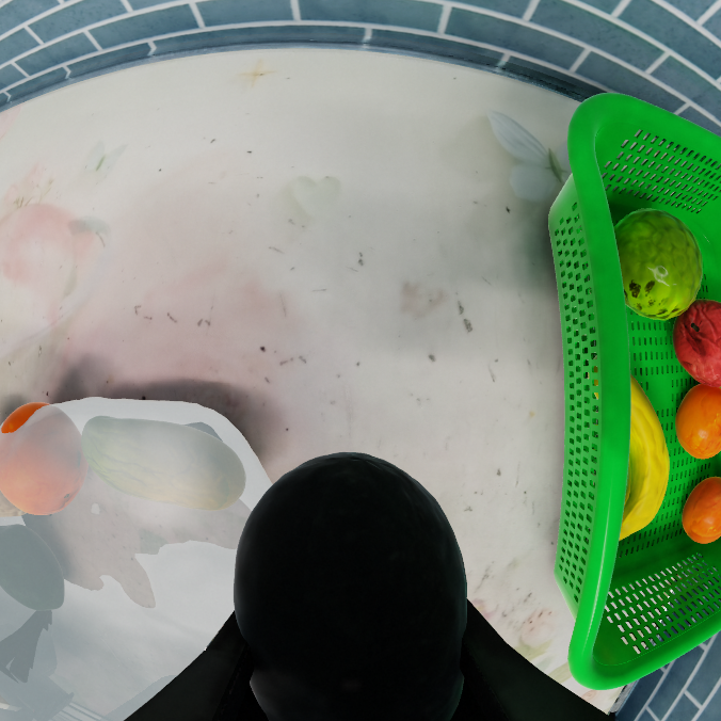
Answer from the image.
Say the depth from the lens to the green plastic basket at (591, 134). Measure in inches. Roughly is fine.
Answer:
Depth: 5 in.
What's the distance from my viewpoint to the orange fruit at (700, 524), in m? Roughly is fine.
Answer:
I'd estimate 0.20 m.
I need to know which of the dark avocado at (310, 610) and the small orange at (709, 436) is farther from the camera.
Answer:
That's the small orange.
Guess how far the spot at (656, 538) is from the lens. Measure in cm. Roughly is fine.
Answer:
Estimated at 23 cm.
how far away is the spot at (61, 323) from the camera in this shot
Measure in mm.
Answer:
About 230 mm.
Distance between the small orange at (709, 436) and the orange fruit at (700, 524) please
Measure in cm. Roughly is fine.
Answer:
approx 8 cm
